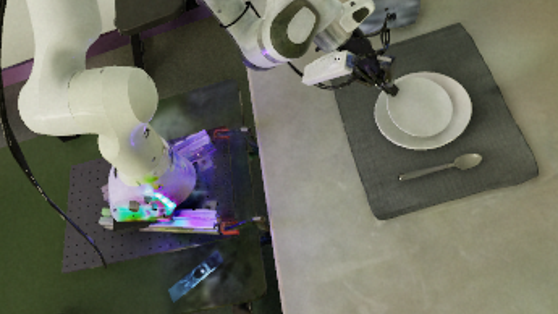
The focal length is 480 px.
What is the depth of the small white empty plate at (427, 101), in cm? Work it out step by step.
True size ≈ 14.1 cm
Edges: (386, 106), (452, 106)
Size in the image = 452 − 386 = 66 px
Distance from the camera = focal length × true size ÷ size in the image = 480 × 14.1 ÷ 66 = 102.5 cm
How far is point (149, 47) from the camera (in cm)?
252.4
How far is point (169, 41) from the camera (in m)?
2.501
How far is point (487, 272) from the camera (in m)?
0.878
